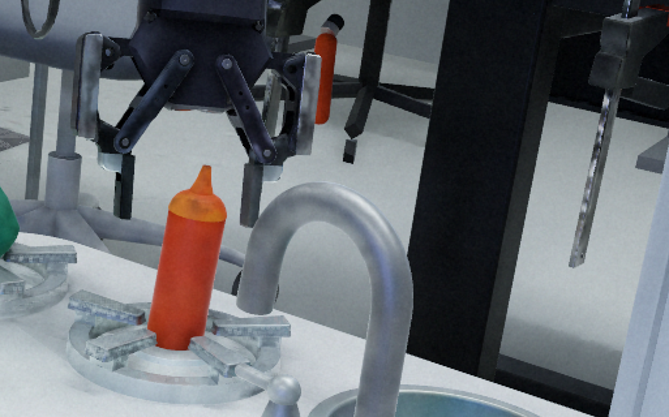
Prompt: Along the optical axis, what's the offset from the tap spout at 385,351 to the red sauce bottle at 191,291? Report lengths in centimeters. Spell it out.
Response: Eighteen centimetres

Prompt: Depth of the spot at pixel 574,103 from the viewer? Report lengths in centimeters. Spell it out.
Response: One hundred forty-four centimetres

Prompt: Verify: the spot at pixel 634,411 has smaller depth from the camera than the spot at pixel 267,140. Write 1 for yes and 0 for no.
Response: 1

Prompt: How far is it from the red sauce bottle at 191,291 over to the tap spout at 385,351? Report lengths in centimeters. Spell it out.
Response: Twenty-one centimetres

Prompt: distance camera the spot at pixel 150,65
Report lengths in centimeters. Spell it out.
Response: Seventy-nine centimetres

Prompt: What depth does the camera see the spot at pixel 140,278 at? Report lengths in centimeters. Spell it out.
Response: Ninety-seven centimetres

Prompt: How far is the spot at pixel 631,377 located from the spot at pixel 150,65? Report lengths in centimeters. Spell it out.
Response: Thirty-eight centimetres

Prompt: What distance is there between the spot at pixel 634,411 and the spot at pixel 574,103? Report lengths in centimeters. Spell it out.
Response: Ninety-five centimetres

